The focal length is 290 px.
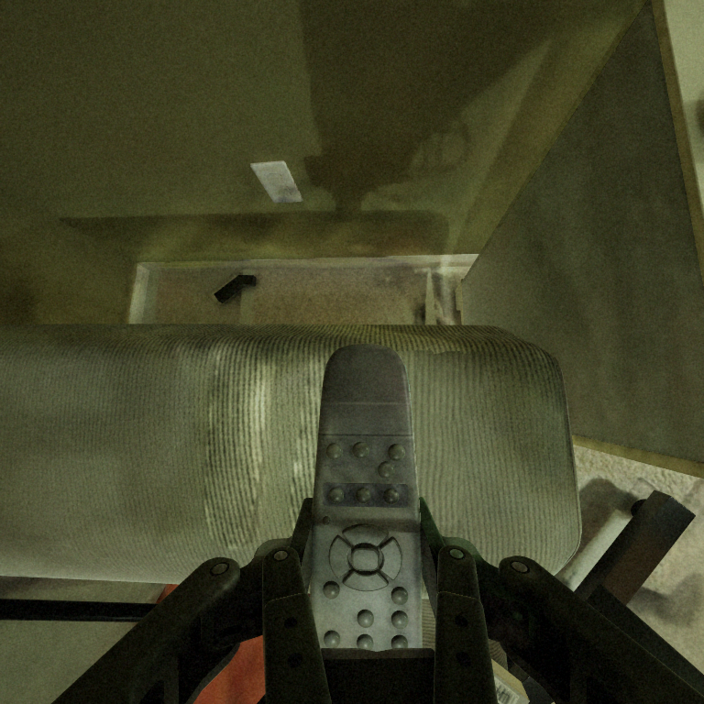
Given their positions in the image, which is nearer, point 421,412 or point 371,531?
point 371,531

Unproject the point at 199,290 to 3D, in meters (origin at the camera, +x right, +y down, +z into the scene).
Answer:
(-0.562, -0.228, 1.086)

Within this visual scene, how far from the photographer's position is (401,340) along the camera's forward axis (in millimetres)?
310

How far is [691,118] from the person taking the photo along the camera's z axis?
0.21 meters

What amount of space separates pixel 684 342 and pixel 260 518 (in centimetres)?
36.9

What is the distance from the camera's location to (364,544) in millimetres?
121

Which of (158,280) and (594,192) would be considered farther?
(158,280)

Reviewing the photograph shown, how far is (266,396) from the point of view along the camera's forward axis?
0.927 ft

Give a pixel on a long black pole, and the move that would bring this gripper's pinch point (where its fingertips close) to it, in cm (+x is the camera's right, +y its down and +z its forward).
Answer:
[14,608], offset (-38.9, 21.0, 18.7)

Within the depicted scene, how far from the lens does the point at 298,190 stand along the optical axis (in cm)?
66.1

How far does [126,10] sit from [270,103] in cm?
18.4

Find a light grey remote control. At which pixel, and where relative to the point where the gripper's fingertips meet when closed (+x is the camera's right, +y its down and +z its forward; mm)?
[361,555], offset (-2, 1, -28)

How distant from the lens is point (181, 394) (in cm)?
29.5

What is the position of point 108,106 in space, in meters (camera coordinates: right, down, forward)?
(-0.404, -0.407, 0.489)

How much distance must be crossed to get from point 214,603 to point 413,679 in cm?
5.7

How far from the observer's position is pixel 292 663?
62 millimetres

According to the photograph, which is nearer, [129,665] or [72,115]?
[129,665]

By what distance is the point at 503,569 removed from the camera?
9.4 cm

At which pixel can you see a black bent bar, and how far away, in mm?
[233,286], 1040 mm

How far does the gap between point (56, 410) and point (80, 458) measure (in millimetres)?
58
